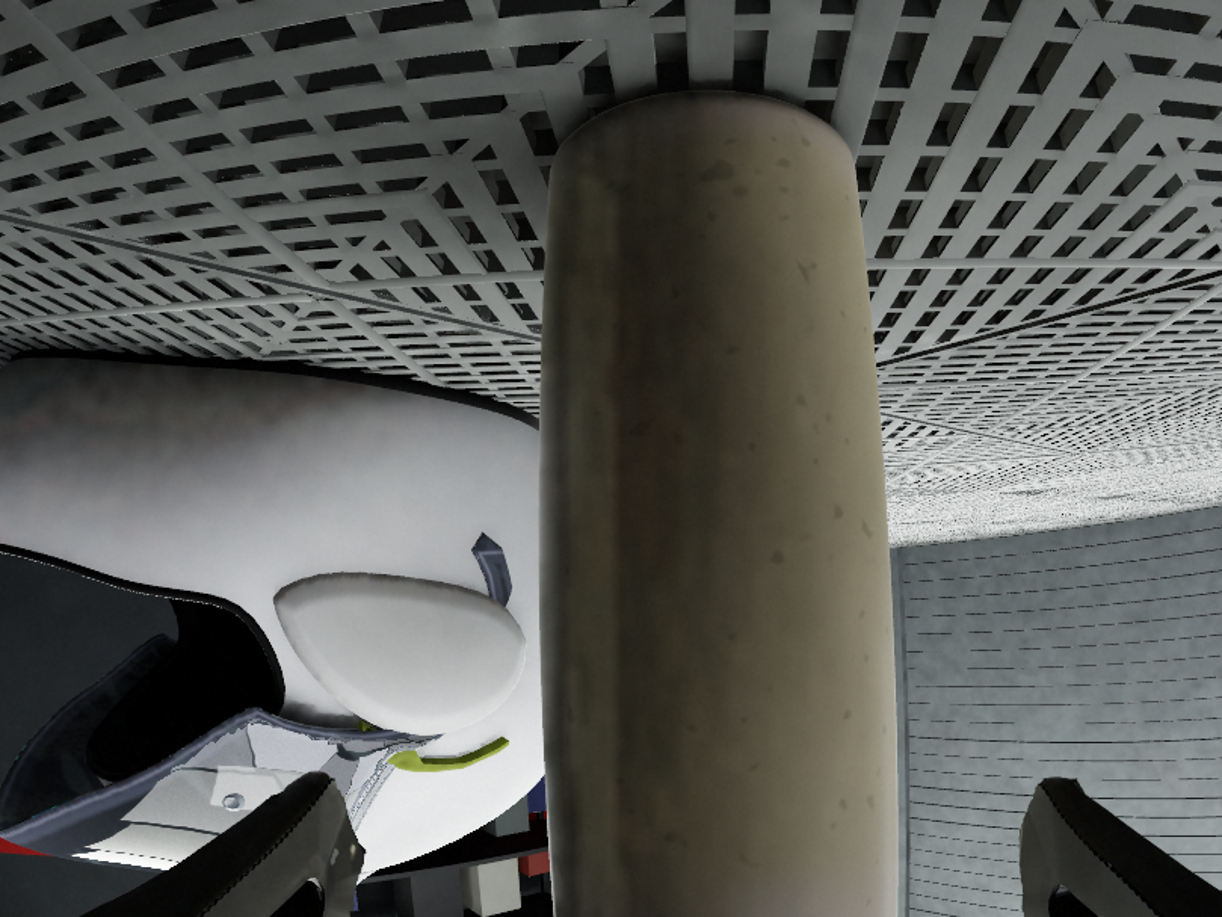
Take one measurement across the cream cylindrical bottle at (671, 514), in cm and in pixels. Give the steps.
Actual size ≈ 5.5 cm
Endpoints: (538, 517), (886, 511)
Size in the image = √((886 - 538)² + (517 - 511)²) = 348 px
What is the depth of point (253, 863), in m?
0.061
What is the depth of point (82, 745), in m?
0.292
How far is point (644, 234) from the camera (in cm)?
12.0
